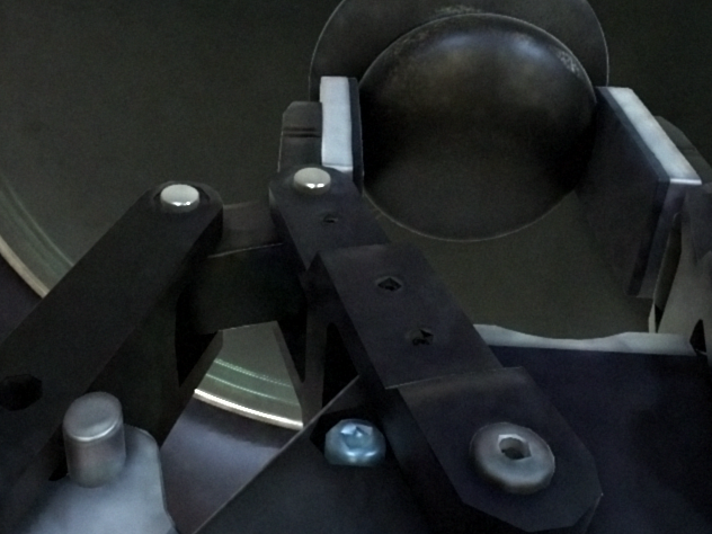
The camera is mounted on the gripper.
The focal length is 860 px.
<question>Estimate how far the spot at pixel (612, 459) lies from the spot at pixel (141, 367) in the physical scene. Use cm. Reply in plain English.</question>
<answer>It comes to 5.1 cm.</answer>
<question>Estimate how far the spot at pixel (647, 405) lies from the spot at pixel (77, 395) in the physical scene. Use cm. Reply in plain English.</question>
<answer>It comes to 5.8 cm.</answer>
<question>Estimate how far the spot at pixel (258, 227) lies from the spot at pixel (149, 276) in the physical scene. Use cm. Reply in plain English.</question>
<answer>It comes to 2.3 cm.</answer>
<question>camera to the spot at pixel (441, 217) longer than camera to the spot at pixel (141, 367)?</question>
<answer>Yep.</answer>
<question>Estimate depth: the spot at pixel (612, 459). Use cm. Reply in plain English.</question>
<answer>Roughly 8.7 cm from the viewpoint.</answer>
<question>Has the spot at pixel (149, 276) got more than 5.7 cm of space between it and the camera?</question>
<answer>Yep.</answer>
